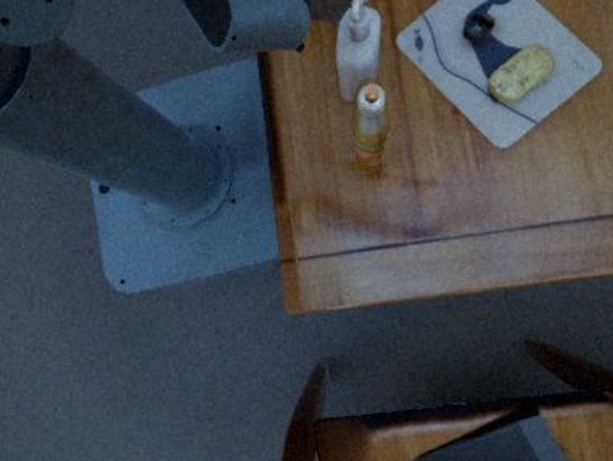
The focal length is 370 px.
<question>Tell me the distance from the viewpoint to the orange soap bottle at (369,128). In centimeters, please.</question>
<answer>about 44.5 centimetres</answer>
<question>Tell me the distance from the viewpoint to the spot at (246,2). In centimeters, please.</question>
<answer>about 27.5 centimetres</answer>
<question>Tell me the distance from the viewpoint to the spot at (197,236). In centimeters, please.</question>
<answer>about 88.4 centimetres</answer>
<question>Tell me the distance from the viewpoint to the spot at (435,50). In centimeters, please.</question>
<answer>about 62.2 centimetres</answer>
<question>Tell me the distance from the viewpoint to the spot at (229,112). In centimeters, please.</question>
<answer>about 90.8 centimetres</answer>
